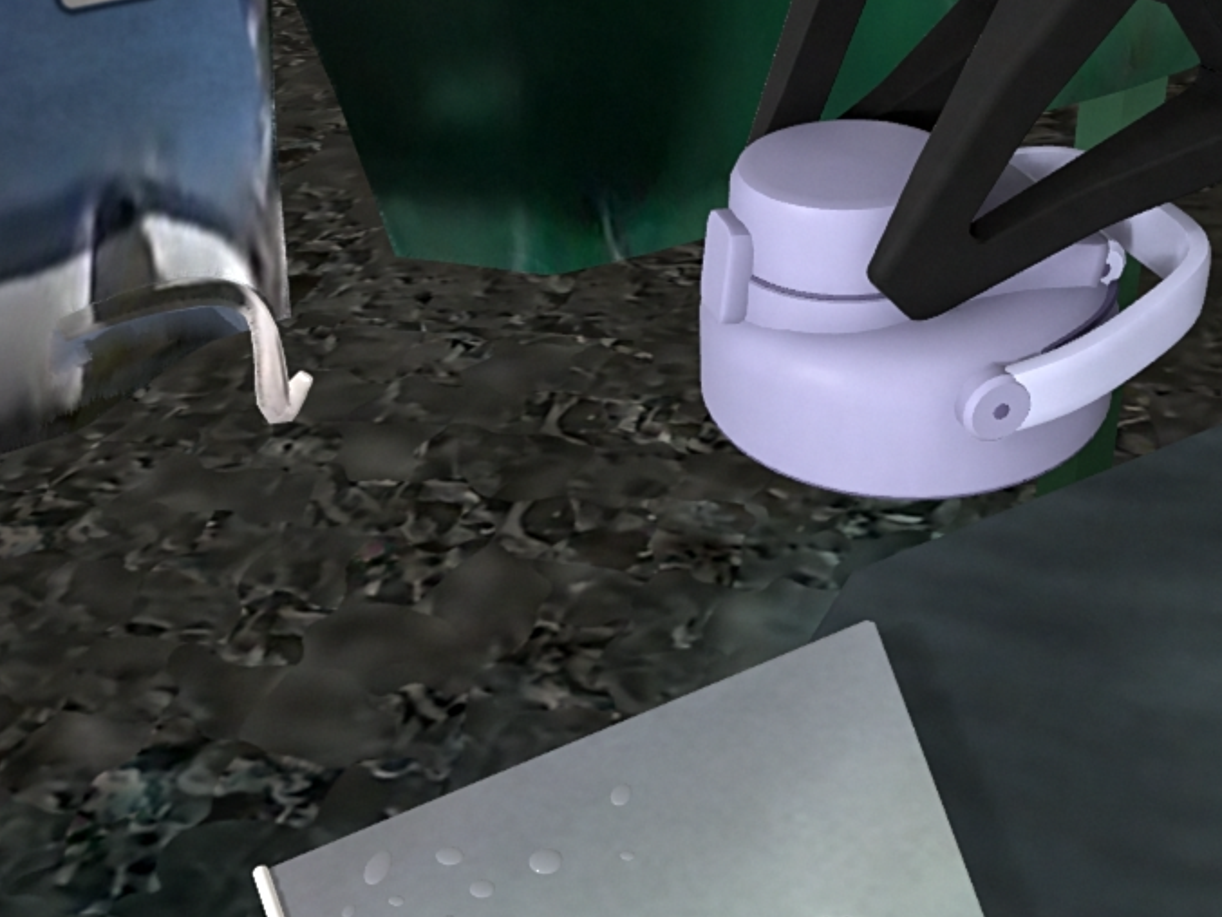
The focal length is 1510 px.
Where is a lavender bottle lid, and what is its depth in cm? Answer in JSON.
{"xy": [805, 194], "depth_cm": 22.7}
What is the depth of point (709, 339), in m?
0.249
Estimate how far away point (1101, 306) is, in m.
0.238
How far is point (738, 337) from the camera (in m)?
0.241
